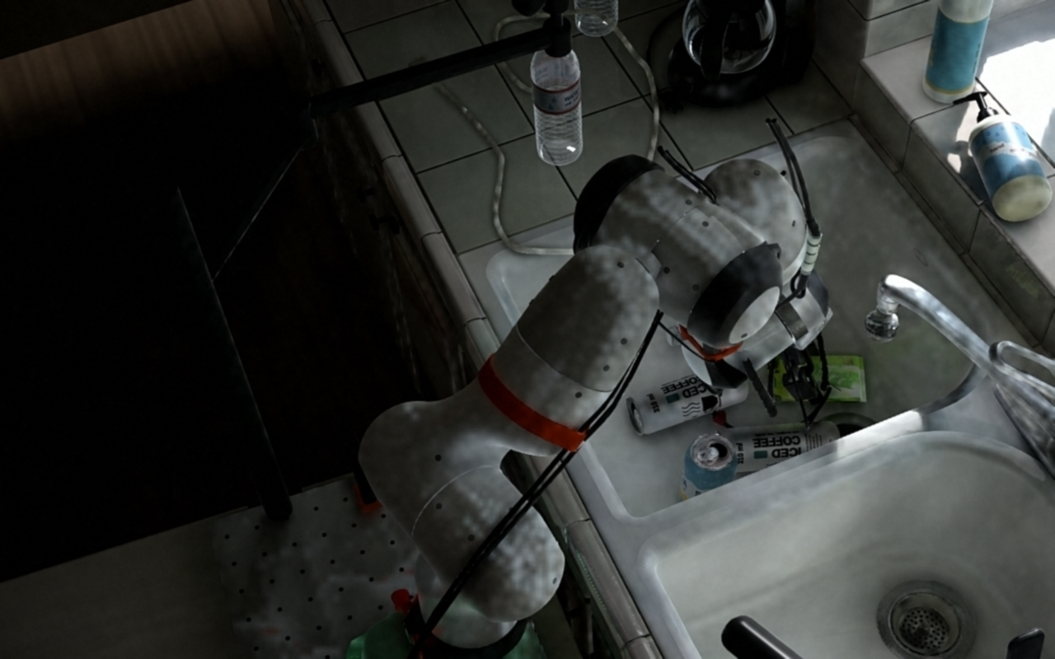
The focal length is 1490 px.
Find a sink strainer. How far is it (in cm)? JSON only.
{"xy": [926, 633], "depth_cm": 177.9}
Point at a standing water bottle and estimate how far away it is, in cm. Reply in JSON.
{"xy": [553, 117], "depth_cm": 189.9}
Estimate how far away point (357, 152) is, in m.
2.370
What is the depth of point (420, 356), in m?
2.478
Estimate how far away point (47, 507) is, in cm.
278.1
